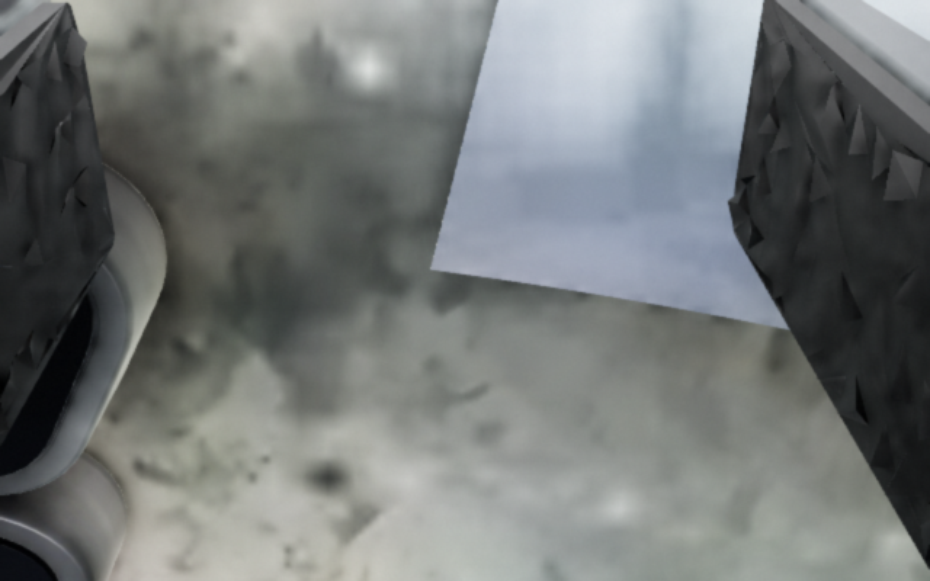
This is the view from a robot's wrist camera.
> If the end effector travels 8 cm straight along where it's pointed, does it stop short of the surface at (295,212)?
no
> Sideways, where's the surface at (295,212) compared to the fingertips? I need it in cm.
2.0 cm left
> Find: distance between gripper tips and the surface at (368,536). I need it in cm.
11.6 cm
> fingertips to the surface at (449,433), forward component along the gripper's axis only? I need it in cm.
5.6 cm
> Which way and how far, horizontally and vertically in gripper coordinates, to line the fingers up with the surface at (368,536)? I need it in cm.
1.2 cm left; 10.1 cm down
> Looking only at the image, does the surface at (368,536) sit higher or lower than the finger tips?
lower
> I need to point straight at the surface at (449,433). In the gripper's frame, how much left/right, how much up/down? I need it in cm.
0.3 cm right; 7.8 cm down
